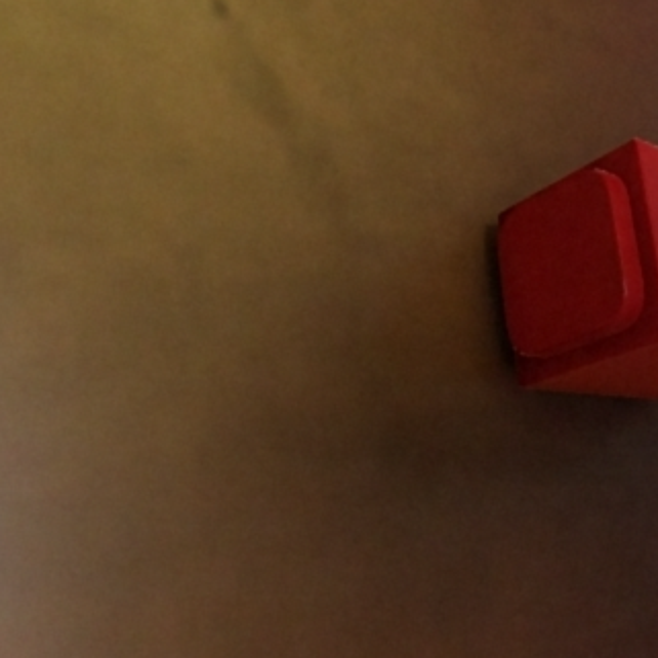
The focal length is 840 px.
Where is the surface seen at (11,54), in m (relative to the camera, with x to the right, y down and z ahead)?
(-0.035, -0.032, 0.107)

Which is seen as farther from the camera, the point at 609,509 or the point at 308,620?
the point at 609,509

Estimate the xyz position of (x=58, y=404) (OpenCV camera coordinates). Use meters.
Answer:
(-0.028, 0.008, 0.099)

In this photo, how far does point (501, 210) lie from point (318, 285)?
43 mm

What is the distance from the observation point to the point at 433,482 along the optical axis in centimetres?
12.1

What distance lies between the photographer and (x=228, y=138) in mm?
120

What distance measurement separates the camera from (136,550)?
0.322 feet

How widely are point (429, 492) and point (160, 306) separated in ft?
0.146

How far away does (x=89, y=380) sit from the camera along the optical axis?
0.101 m

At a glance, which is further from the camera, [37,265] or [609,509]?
[609,509]

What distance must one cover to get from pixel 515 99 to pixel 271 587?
10.0 centimetres

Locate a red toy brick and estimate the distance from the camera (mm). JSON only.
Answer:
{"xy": [609, 288], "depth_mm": 115}

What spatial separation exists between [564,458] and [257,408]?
5.6cm

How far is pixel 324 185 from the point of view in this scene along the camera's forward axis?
12.6 cm

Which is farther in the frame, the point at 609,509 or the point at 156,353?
the point at 609,509

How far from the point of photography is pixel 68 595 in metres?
0.094

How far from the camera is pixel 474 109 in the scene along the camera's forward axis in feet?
0.489

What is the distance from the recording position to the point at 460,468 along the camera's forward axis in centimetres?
12.4
